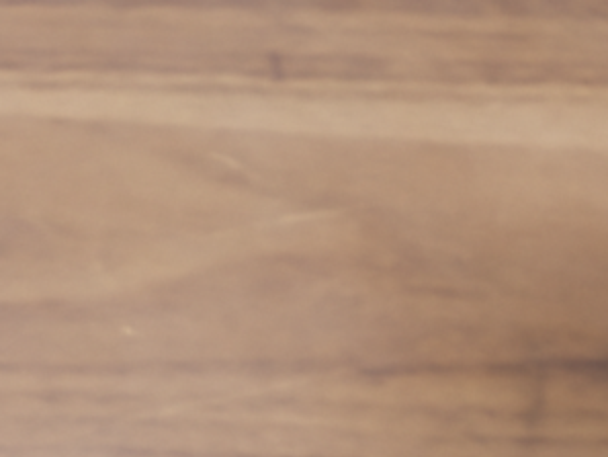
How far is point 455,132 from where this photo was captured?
22.5 cm

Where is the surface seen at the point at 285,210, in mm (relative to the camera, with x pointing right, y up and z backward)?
(-3, 3, -223)

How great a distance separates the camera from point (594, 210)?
0.219 m

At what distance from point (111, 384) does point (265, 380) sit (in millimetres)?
25

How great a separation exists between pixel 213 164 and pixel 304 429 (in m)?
0.048

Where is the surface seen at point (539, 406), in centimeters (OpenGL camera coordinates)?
(3.8, -2.8, -20.9)

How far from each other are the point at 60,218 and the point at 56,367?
0.025 m

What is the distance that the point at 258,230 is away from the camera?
223 mm

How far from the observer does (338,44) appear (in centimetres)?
23.2

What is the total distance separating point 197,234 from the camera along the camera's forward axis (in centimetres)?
22.3

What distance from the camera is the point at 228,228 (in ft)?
0.732

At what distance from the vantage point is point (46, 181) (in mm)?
229

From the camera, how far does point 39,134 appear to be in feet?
0.759

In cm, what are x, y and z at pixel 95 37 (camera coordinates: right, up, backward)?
(-3.6, 3.3, -23.6)

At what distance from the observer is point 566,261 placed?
0.710 ft

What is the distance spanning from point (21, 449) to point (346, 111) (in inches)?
3.02
